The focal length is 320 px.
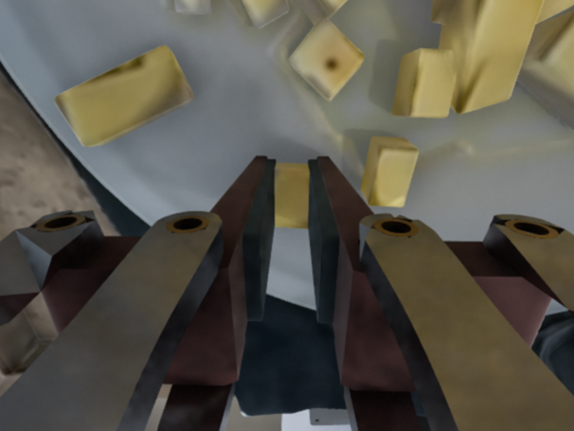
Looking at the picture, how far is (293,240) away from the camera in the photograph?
0.122 metres

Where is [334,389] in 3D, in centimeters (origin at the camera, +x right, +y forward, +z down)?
(2.0, 13.4, 7.5)

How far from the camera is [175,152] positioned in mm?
110

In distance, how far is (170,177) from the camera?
113mm

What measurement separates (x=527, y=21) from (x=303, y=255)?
0.092 meters

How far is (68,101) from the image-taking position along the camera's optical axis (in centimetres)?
9.0

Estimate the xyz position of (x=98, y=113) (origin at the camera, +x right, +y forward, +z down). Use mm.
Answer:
(-55, 91, -29)

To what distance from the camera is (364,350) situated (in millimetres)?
47

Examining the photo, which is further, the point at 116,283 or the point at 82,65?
the point at 82,65

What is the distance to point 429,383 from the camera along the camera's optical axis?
23 mm

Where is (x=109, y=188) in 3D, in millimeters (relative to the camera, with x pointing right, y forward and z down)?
(-65, 115, -10)

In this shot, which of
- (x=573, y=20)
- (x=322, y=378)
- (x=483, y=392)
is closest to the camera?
(x=483, y=392)

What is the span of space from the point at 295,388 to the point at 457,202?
10.2 cm

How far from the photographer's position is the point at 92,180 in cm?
12.1

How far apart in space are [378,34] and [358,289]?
84 mm

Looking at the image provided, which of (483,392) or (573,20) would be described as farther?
(573,20)

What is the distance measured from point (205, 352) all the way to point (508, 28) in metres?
0.096

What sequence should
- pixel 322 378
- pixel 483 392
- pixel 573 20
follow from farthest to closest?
pixel 322 378, pixel 573 20, pixel 483 392

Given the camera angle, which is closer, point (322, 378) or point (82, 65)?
point (82, 65)

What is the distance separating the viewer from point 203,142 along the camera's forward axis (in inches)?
4.26

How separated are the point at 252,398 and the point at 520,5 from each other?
0.158m

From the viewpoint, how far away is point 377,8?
3.67 inches

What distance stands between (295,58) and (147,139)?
0.056m
